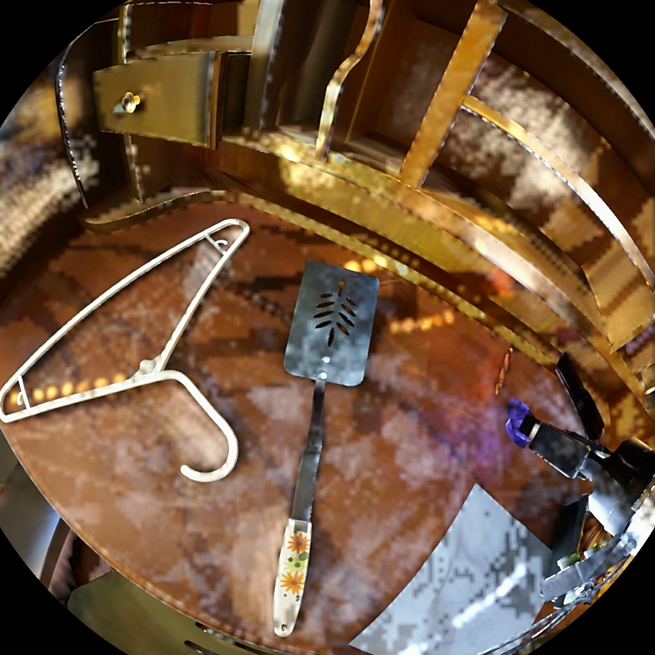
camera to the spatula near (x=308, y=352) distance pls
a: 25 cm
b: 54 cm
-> a
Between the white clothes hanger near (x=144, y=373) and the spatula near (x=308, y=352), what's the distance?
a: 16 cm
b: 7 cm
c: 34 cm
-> a
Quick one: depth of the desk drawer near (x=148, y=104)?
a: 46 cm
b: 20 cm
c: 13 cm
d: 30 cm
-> c
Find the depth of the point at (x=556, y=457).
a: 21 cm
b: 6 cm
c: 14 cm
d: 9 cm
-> c
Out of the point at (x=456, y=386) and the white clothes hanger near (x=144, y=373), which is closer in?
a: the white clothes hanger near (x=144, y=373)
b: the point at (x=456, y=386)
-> a
